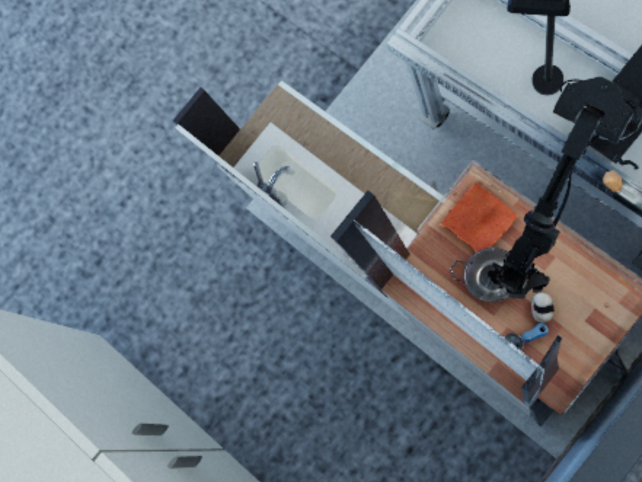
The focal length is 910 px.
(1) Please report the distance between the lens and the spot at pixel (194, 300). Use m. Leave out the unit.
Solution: 2.37
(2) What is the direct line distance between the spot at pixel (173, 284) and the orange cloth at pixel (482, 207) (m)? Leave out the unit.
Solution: 1.01
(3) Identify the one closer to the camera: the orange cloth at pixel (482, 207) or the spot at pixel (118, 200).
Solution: orange cloth at pixel (482, 207)
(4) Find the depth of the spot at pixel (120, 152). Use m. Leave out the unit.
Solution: 2.51
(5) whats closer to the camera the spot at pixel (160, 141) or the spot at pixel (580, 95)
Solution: spot at pixel (580, 95)
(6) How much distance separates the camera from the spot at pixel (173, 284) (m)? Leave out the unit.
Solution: 2.39
